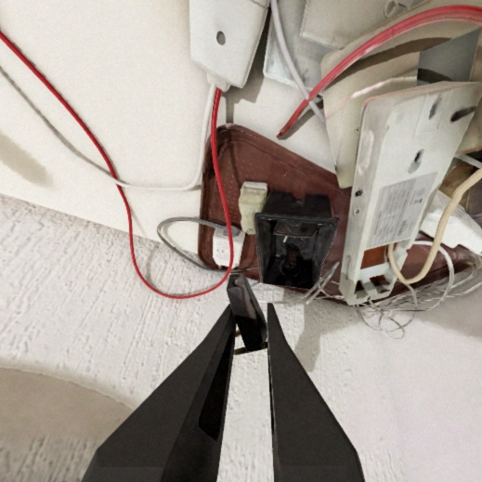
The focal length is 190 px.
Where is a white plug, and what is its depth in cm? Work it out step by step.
Pixel: (222, 25)
Edges: (190, 31), (262, 31)
Size in the image = 262 − 190 = 72 px
Physical size ≈ 3.6 cm
Distance from the camera = focal length × physical size / size in the image = 190 × 3.6 / 72 = 9.5 cm
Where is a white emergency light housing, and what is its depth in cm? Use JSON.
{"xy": [432, 133], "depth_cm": 9.5}
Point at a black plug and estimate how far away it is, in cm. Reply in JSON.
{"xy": [241, 307], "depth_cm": 10.0}
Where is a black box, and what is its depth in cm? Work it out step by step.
Pixel: (305, 210)
Edges: (255, 237), (332, 243)
Size in the image = √((332 − 255)² + (243 − 237)²) = 77 px
Physical size ≈ 6.6 cm
Distance from the camera = focal length × physical size / size in the image = 190 × 6.6 / 77 = 16.3 cm
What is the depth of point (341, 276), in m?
0.199
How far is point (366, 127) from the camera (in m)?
0.103
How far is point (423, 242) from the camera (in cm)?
17.2
